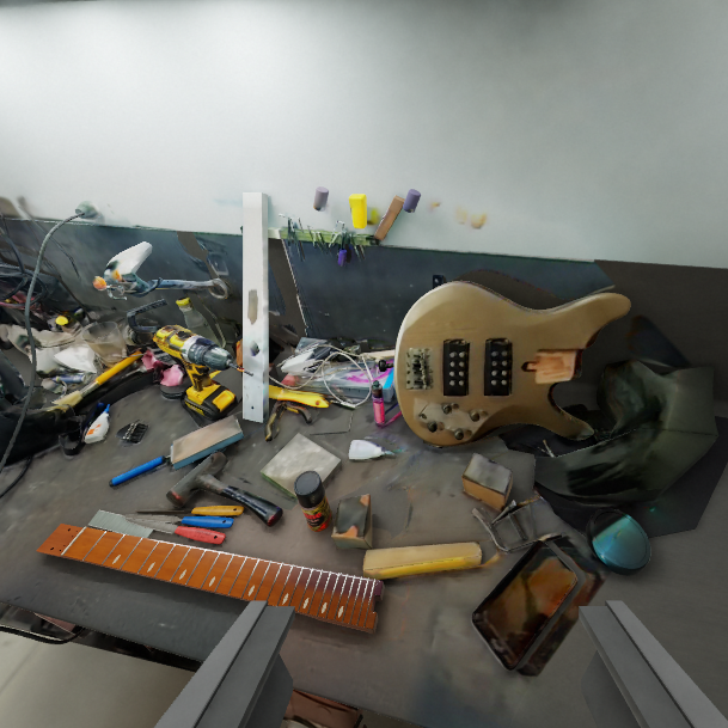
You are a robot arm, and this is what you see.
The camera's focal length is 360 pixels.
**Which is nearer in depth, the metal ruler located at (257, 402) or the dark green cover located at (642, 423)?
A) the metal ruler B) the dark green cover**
B) the dark green cover

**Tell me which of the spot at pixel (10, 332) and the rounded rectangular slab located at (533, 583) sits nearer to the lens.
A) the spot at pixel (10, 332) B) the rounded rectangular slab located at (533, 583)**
B) the rounded rectangular slab located at (533, 583)

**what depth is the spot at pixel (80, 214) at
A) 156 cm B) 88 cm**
B) 88 cm

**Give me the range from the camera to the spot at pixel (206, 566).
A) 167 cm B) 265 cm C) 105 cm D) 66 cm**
D) 66 cm

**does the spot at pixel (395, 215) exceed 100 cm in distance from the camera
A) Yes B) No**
B) No

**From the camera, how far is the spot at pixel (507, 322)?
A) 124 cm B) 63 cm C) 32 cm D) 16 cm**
B) 63 cm

